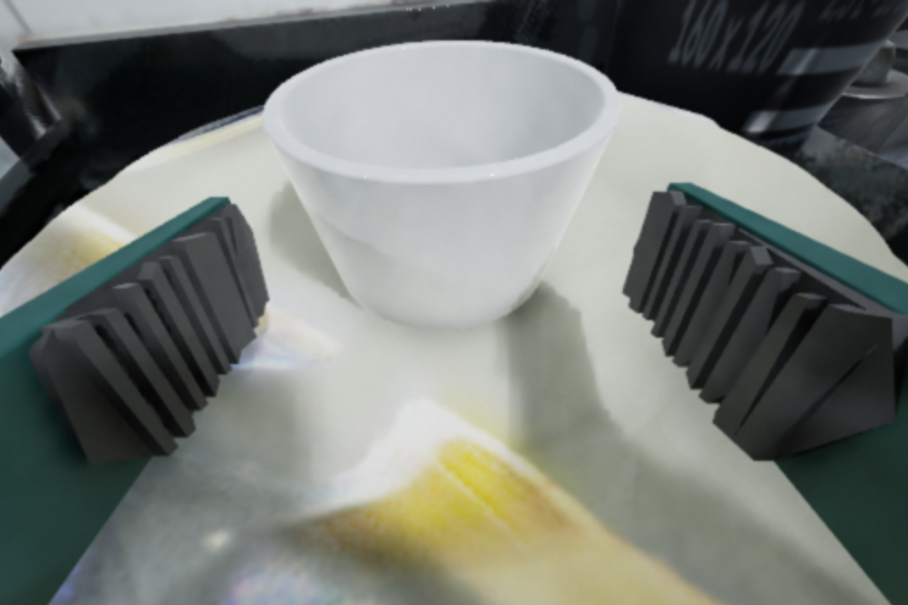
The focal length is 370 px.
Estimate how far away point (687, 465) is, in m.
0.07
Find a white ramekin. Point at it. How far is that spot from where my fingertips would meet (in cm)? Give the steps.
Where the fingertips would meet: at (445, 247), depth ≈ 7.8 cm
White ramekin: at (461, 129), depth ≈ 12.6 cm
Forward = object depth − fingertip depth = 12.6 − 7.8 = 4.8 cm
Right of the fingertips ≈ 0.8 cm
Down from the fingertips ≈ -4.9 cm
Straight-line distance = √(forward² + right² + down²) = √(4.8² + 0.8² + (-4.9)²) = 6.9 cm
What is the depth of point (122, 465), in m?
0.05
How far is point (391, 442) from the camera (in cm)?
8.3
